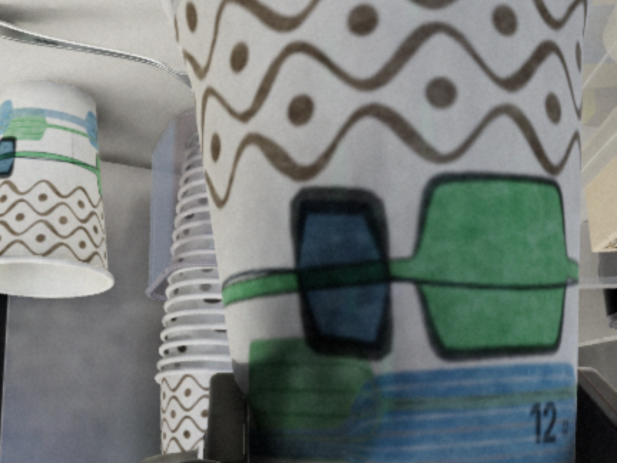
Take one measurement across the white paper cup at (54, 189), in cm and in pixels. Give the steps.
Physical size ~ 13.4 cm
Edges: (33, 296), (75, 87)
Size in the image = sqrt((75 - 33)**2 + (296 - 87)**2) = 213 px
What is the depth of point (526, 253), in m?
0.137
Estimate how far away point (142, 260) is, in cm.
61.6
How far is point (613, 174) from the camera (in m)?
0.441
